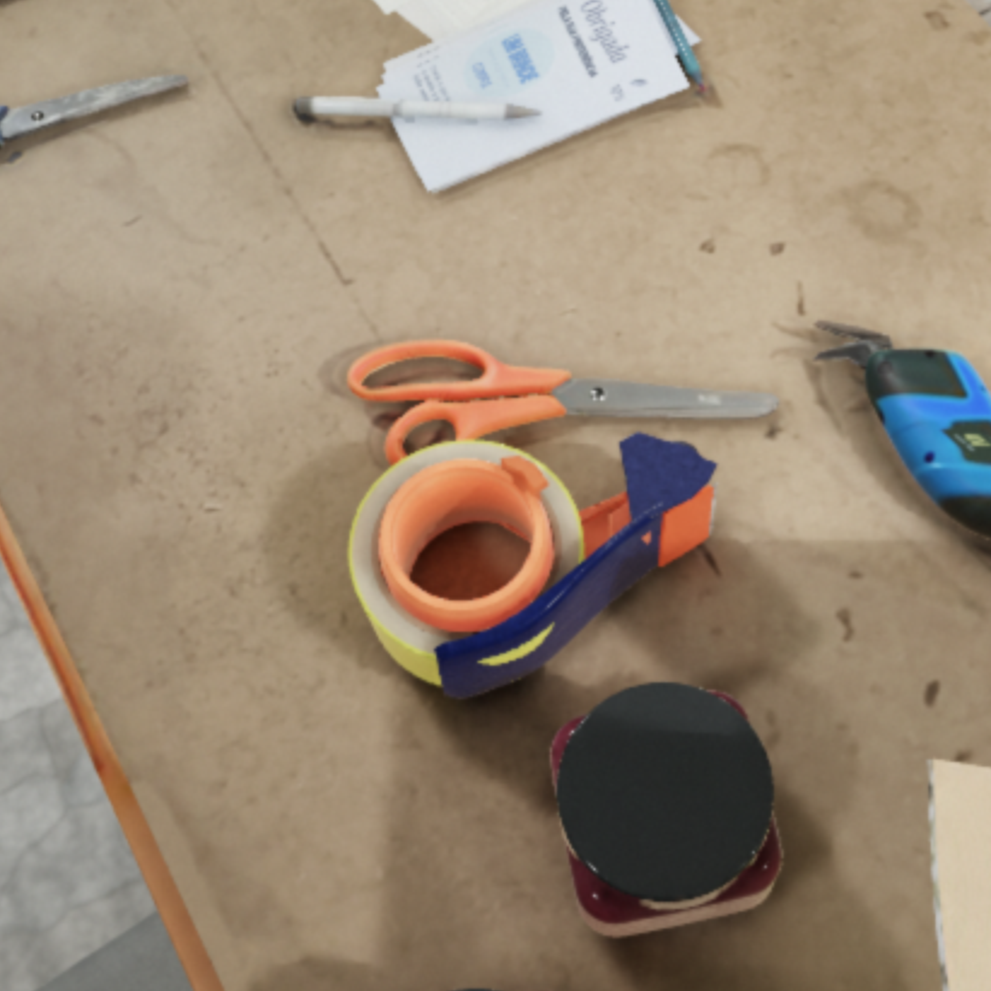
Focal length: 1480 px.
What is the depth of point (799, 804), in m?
0.643
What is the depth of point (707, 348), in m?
0.748
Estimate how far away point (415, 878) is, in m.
0.632
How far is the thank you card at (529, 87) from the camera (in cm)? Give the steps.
Real size ≈ 16.2 cm
Endpoints: (403, 147), (660, 26)
Apparent size = sqrt((660 - 403)^2 + (147 - 26)^2) = 284 px
Distance = focal length * real size / apparent size = 1480 * 16.2 / 284 = 84.4 cm
